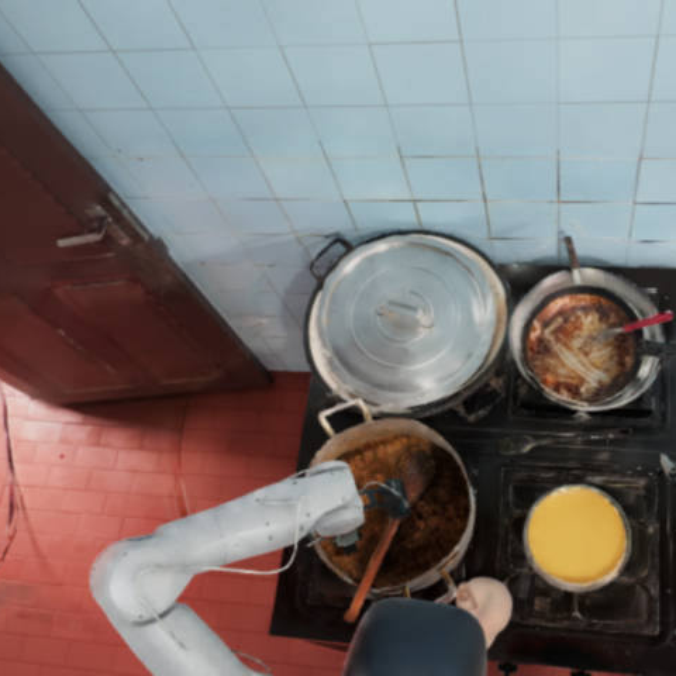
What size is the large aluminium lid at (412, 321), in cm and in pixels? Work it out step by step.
Real size ≈ 38.3 cm
Edges: (315, 321), (495, 321)
Apparent size = 495 - 315 = 180 px
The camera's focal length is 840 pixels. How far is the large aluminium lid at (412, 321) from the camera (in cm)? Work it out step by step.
Distance = focal length × real size / apparent size = 840 × 38.3 / 180 = 178.7 cm
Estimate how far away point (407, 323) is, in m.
1.760
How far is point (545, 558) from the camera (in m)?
1.594
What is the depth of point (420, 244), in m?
1.832
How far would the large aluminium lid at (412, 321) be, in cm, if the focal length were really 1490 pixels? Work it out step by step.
Distance = focal length × real size / apparent size = 1490 × 38.3 / 180 = 317.0 cm
